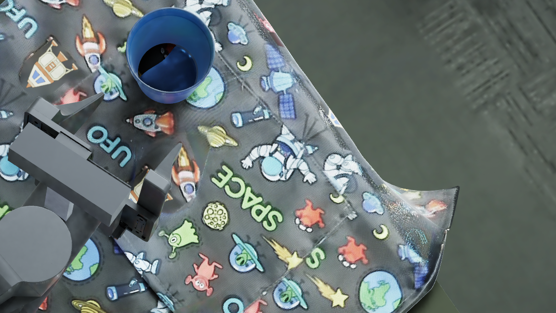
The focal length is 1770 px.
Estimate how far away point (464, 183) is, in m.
2.354
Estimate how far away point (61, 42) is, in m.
1.558
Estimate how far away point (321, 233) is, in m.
1.548
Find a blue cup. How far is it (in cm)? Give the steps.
Position in the image: (181, 63)
Edges: (138, 84), (201, 20)
Apparent size = √((201 − 138)² + (84 − 20)²) = 90 px
Actual size ≈ 7.7 cm
Depth = focal length × actual size ÷ apparent size = 1770 × 7.7 ÷ 90 = 151.4 cm
